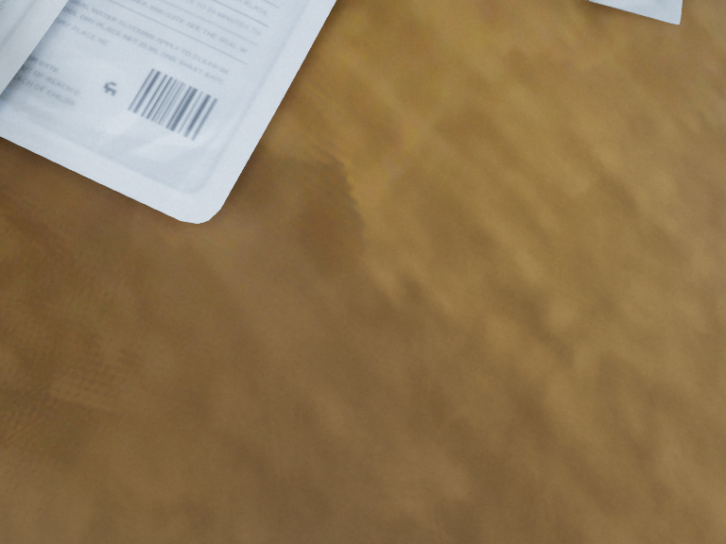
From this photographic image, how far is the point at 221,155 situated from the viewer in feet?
0.704

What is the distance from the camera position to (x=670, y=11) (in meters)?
0.248

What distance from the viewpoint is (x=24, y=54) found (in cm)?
21.2

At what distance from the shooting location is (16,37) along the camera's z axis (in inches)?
8.39

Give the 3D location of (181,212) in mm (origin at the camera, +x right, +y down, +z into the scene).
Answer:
(-43, -14, 209)

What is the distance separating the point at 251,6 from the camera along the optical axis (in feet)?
0.742

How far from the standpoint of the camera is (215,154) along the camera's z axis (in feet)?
0.704

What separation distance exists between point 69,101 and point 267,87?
0.048 m

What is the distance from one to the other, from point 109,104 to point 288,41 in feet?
0.157

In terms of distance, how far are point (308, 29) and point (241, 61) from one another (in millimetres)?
20

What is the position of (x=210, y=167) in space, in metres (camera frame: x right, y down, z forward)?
(-0.037, -0.025, 0.213)

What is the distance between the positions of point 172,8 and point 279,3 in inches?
1.07

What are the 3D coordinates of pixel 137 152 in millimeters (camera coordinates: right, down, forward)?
(-54, -29, 212)

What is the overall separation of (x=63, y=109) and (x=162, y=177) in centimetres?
3.0

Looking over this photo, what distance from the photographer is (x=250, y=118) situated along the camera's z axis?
219 millimetres

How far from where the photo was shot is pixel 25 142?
0.690 ft

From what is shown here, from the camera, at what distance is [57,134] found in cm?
21.2
